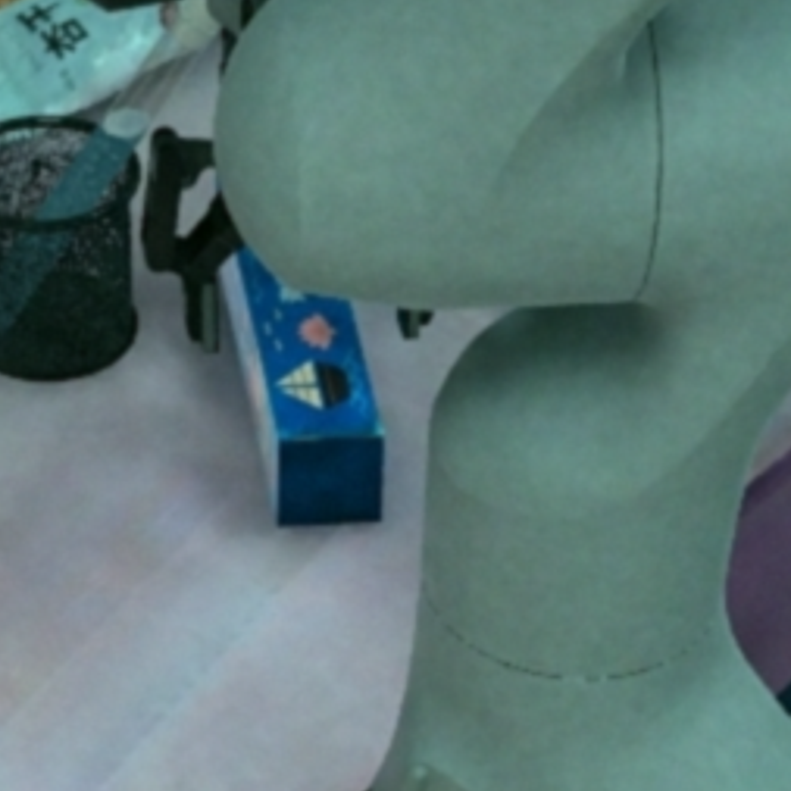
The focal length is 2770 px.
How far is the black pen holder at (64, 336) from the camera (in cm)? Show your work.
Physical size ≈ 12.6 cm
Edges: (42, 116), (42, 380)
Apparent size = 380 - 116 = 264 px
Distance from the camera = focal length × physical size / apparent size = 2770 × 12.6 / 264 = 132.2 cm
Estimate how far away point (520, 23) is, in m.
0.783
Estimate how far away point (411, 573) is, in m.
1.235
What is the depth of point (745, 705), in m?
1.011
